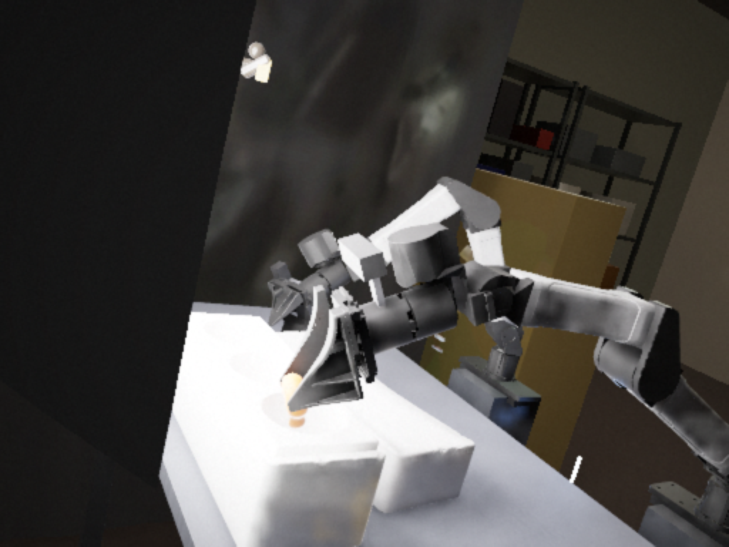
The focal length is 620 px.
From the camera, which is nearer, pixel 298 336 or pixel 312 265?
pixel 298 336

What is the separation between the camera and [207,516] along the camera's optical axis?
68.6cm

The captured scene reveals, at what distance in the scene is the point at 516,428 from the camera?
1328mm

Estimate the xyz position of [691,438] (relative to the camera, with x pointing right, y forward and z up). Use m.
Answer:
(0.445, 0.851, -0.224)

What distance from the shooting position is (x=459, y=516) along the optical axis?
2.656 feet

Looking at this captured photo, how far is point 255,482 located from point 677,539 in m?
0.67

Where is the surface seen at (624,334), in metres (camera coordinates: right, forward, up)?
(0.317, 0.762, -0.074)

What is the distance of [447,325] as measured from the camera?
693mm

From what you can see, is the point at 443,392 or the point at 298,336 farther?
the point at 443,392

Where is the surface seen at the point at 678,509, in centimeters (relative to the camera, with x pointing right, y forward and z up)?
(48.6, 96.5, -36.4)

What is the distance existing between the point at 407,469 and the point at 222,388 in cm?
24.7

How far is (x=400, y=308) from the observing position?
0.68 m

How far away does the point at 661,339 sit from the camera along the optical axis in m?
0.76

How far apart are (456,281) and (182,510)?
394 millimetres

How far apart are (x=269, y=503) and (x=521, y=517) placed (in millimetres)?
395

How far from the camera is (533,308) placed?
708 mm

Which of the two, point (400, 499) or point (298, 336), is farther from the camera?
point (298, 336)

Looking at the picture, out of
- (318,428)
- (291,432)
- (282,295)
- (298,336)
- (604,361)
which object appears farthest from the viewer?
(282,295)

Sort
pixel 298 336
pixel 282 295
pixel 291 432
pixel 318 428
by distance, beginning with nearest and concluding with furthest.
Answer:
pixel 291 432, pixel 318 428, pixel 298 336, pixel 282 295

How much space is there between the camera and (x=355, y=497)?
67.2 centimetres

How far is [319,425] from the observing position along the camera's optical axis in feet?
2.47

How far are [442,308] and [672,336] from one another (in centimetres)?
30.4

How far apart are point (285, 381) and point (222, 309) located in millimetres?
723
